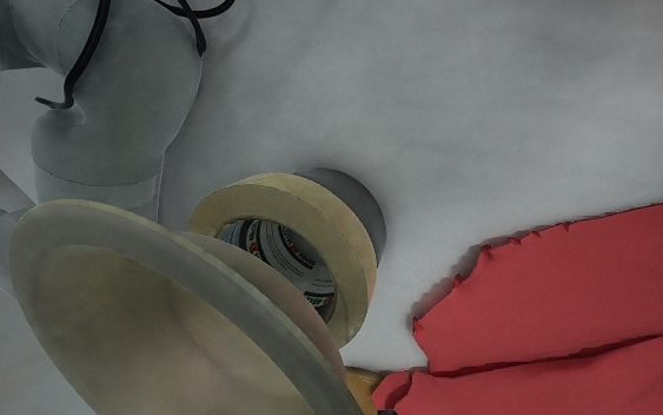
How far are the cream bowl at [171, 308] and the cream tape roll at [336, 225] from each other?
Approx. 10.2 centimetres.

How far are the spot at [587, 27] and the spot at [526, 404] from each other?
Approx. 25.5 centimetres.

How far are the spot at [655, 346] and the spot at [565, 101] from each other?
Approx. 16.6 centimetres.

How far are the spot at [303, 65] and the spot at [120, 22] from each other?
Approx. 9.4 centimetres.

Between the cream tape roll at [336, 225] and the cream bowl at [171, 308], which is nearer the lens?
The cream tape roll.

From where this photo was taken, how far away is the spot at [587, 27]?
Approx. 11.4 centimetres.

